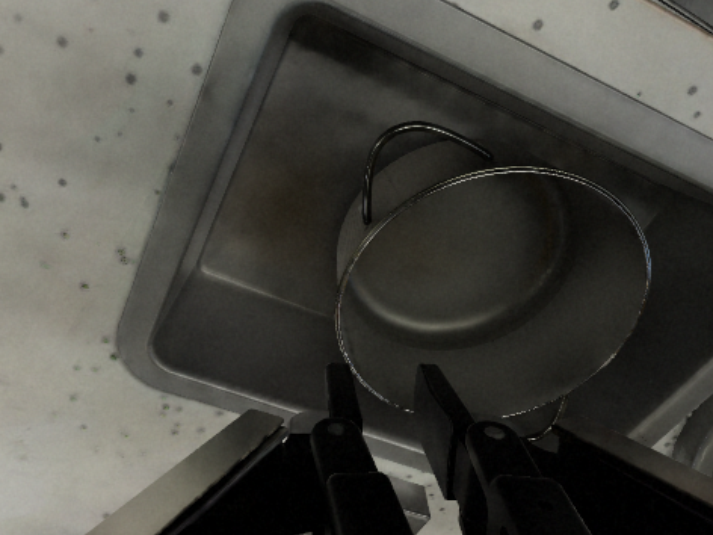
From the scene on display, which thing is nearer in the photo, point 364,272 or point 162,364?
point 162,364

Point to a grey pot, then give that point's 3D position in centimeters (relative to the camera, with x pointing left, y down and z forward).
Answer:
[543, 263], at (-9.7, -0.3, 28.9)

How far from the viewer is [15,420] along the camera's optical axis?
8.80 inches

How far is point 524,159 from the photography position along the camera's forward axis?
0.693ft

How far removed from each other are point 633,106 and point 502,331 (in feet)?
0.481

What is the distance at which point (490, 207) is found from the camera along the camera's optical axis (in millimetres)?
269

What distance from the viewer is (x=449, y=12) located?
0.156 metres

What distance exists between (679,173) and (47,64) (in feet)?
0.711

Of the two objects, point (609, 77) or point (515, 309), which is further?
point (515, 309)

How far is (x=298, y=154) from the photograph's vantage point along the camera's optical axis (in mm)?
243

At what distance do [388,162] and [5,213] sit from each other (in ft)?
0.549

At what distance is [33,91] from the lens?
151 millimetres

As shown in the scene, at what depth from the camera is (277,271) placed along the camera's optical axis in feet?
0.903

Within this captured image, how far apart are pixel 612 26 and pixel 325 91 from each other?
11.2cm

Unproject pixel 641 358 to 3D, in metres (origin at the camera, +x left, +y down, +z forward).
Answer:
(-0.135, 0.043, 0.272)

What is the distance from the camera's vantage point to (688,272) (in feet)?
0.866

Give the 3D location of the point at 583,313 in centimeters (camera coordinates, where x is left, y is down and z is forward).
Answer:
(-10.6, 2.1, 26.4)
